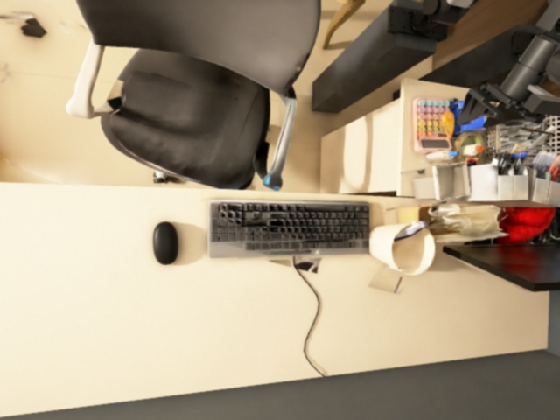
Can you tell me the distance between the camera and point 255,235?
0.818 metres

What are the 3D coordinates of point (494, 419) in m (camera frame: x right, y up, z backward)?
(0.500, -0.488, -0.751)

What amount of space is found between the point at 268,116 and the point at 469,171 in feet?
2.133

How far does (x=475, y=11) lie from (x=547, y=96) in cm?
124.9

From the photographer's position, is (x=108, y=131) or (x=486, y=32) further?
(x=486, y=32)

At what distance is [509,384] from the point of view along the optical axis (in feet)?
2.960

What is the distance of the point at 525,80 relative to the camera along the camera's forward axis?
61.8 cm

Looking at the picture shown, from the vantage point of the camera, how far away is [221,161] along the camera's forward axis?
1074 mm

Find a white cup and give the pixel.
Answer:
(405, 260)

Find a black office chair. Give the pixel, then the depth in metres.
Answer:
[184, 65], 1.019 metres

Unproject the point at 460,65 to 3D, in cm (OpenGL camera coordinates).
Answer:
(72.1, 57.8, -128.7)

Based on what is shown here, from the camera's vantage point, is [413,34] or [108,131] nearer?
[413,34]

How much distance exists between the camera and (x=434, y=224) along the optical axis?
34.49 inches

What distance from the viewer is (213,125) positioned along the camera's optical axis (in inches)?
41.69

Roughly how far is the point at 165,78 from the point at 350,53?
677mm

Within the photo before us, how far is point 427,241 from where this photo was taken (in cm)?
83.6

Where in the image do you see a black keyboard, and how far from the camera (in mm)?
[334, 227], 877 mm

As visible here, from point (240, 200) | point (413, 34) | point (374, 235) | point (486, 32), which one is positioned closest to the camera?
point (240, 200)

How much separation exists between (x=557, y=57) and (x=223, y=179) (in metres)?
0.876

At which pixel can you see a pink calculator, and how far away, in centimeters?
[428, 133], 94.0 centimeters

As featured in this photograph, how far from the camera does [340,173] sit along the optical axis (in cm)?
140.5
